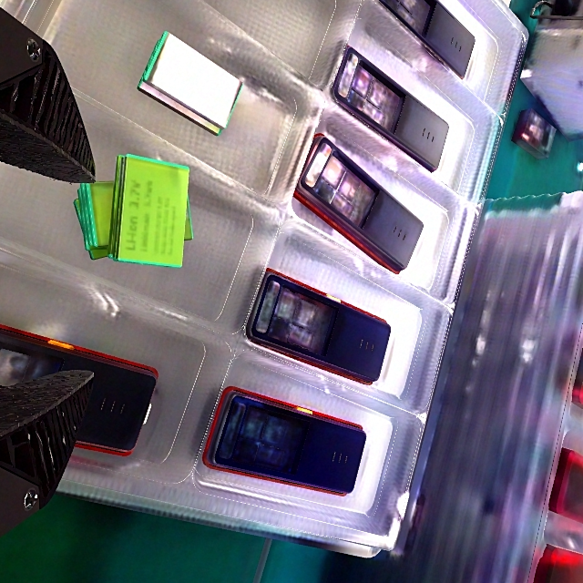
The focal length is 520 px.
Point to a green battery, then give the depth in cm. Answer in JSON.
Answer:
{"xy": [146, 203], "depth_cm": 27.5}

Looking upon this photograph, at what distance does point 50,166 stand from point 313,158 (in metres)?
0.228

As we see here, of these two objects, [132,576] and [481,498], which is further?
[481,498]

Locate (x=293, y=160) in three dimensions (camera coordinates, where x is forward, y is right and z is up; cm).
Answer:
(35.6, 0.2, 8.9)

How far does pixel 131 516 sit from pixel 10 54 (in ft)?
1.121

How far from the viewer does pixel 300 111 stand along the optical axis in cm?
37.1

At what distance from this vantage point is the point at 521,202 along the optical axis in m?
0.488

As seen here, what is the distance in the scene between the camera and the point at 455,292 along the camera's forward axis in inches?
17.01

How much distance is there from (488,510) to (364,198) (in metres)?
0.265

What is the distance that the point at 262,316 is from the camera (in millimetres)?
340

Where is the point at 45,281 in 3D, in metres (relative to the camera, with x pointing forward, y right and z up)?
(0.285, -0.135, 0.006)

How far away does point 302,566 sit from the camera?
0.482m

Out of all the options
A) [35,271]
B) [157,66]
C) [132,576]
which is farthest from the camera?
[132,576]

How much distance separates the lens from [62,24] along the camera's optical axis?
0.292m

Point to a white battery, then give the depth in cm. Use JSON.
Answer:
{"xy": [183, 66], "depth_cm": 31.7}

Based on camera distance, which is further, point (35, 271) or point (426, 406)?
point (426, 406)

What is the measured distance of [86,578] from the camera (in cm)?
36.1

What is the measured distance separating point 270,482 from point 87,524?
0.130 m

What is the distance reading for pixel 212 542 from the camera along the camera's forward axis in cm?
42.2
